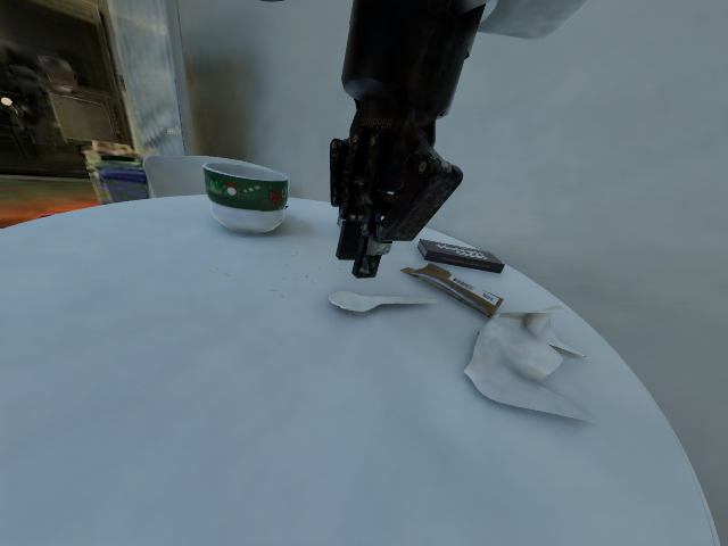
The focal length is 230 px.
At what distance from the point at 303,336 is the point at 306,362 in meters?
0.029

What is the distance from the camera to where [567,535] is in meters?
0.121

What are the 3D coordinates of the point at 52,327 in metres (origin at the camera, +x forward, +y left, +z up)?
(0.166, 0.224, -0.039)

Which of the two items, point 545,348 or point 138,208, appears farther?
point 138,208

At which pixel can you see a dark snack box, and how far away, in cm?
(461,261), 42.9 cm

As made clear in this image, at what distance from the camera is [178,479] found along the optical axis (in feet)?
0.363

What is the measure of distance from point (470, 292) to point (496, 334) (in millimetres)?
80

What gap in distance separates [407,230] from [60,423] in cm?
21.8

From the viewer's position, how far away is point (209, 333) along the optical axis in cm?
18.8

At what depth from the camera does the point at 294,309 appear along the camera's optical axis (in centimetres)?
23.4

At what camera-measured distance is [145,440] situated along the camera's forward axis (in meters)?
0.121

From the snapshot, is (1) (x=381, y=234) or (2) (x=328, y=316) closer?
(1) (x=381, y=234)

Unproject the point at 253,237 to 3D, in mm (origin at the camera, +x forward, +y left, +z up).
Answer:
(367, 176, 57)

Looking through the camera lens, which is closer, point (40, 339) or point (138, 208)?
point (40, 339)

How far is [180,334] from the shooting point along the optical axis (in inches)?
7.14

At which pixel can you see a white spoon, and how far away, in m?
(357, 302), 0.264 m

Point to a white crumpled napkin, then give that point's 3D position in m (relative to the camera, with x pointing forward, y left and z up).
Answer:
[495,366], at (0.212, -0.121, -0.086)

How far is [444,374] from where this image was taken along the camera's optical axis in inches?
7.84

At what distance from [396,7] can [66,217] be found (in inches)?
17.86

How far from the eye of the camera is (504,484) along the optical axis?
0.136m

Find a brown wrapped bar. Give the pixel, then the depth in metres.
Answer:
(433, 273), 0.339 metres
